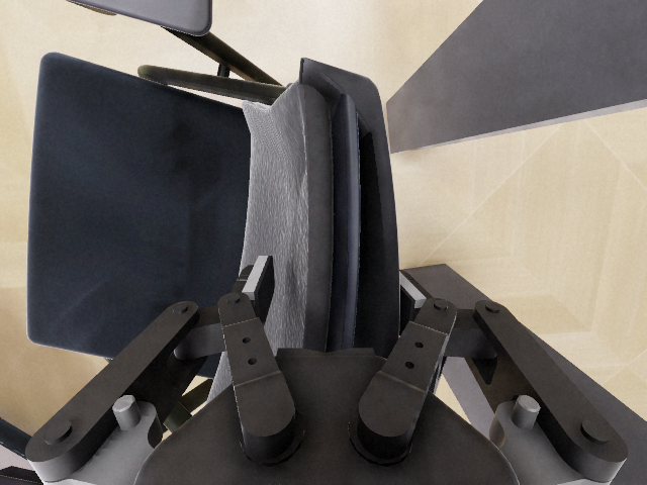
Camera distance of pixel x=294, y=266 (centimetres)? Roughly 16 centimetres
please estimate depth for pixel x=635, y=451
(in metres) Roughly 0.33 metres
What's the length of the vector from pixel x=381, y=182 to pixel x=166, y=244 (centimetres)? Roughly 44 centimetres
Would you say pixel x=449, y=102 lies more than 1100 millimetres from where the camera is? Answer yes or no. No
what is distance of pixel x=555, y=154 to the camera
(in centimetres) Roughly 89 centimetres
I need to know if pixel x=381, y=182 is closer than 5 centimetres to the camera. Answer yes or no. No
